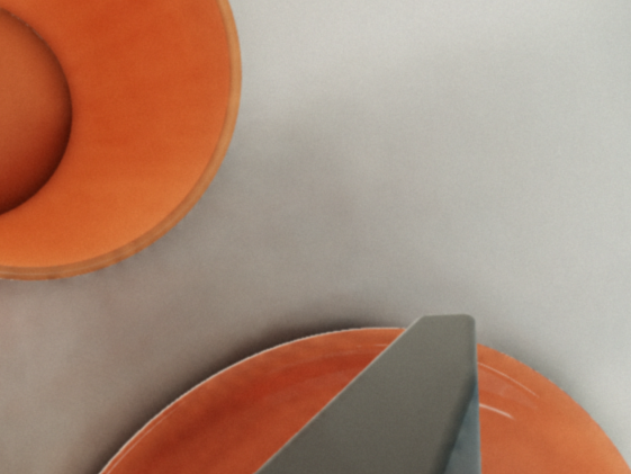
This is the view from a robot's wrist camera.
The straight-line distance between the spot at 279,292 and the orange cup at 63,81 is 41mm.
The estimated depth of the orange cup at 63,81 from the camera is 194mm.
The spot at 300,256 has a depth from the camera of 210mm.
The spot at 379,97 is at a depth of 214mm.
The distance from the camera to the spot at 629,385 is 229mm.
